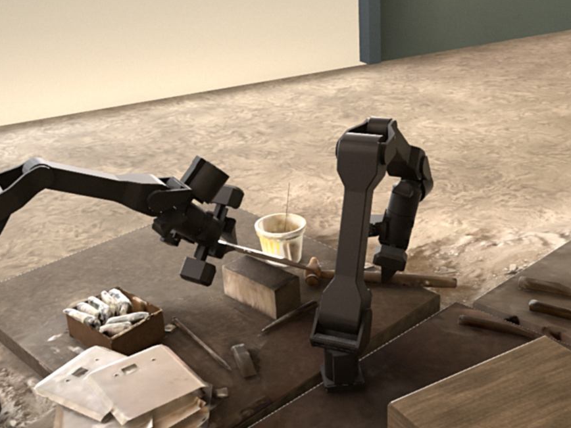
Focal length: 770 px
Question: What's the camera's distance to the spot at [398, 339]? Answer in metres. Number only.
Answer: 1.37

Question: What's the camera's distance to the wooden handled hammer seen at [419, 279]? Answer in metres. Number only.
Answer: 1.52

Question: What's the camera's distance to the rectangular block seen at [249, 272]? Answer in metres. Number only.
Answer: 1.50

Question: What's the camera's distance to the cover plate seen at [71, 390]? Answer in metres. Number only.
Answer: 1.22

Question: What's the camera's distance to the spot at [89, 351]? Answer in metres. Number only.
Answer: 1.32

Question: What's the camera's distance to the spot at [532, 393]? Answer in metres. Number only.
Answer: 0.98

